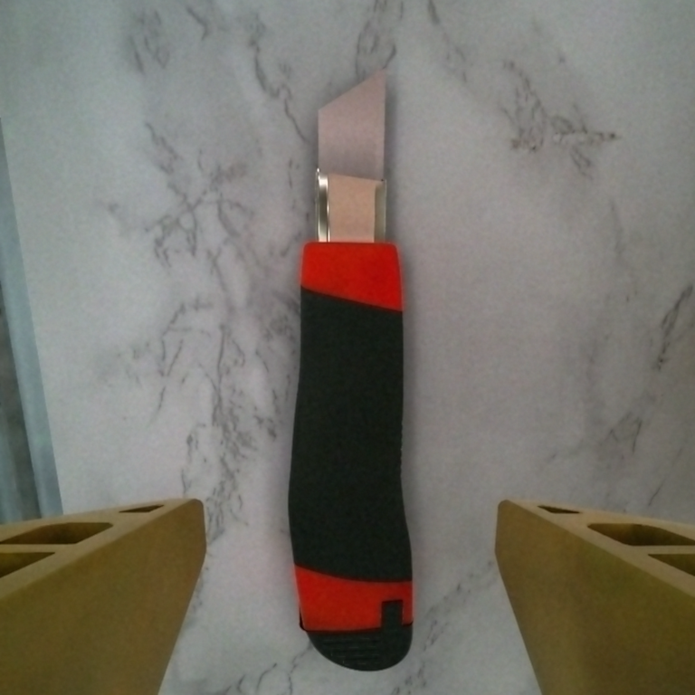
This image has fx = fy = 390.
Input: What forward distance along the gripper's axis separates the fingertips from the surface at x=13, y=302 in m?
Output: 0.063 m
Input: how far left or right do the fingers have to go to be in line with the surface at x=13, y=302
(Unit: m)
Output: left 0.118 m
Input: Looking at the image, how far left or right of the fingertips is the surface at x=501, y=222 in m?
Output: right 0.049 m
